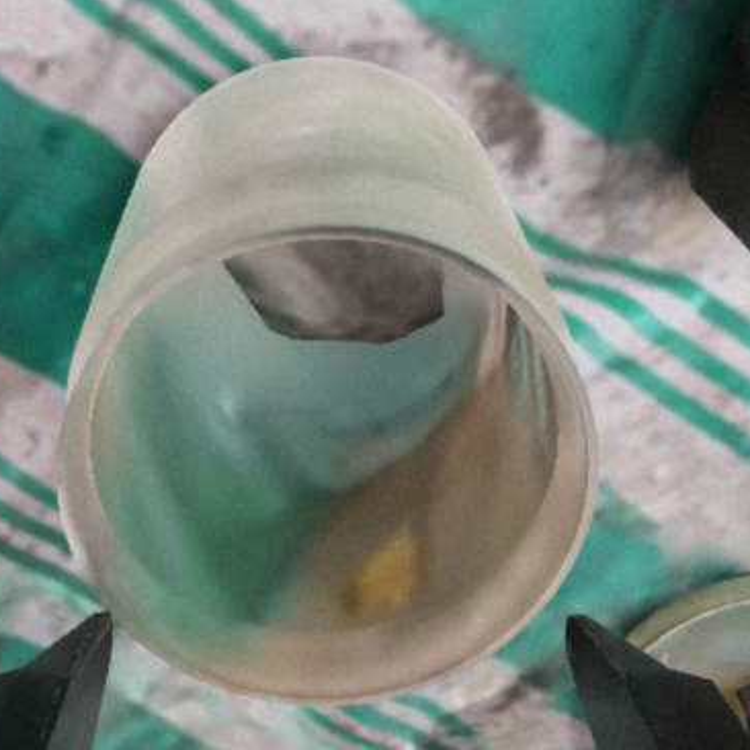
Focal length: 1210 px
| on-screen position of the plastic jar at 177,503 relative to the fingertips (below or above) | Above. |
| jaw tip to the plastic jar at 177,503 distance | 11.1 centimetres. |
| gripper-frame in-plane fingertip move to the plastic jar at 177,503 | 3.8 centimetres left / 1.9 centimetres down. |
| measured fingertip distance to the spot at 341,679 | 6.7 centimetres. |
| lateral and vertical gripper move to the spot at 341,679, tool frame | 0.3 centimetres right / 4.1 centimetres down. |
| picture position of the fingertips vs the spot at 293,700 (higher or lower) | Higher. |
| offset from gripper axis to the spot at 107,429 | 5.3 centimetres left / 0.4 centimetres up. |
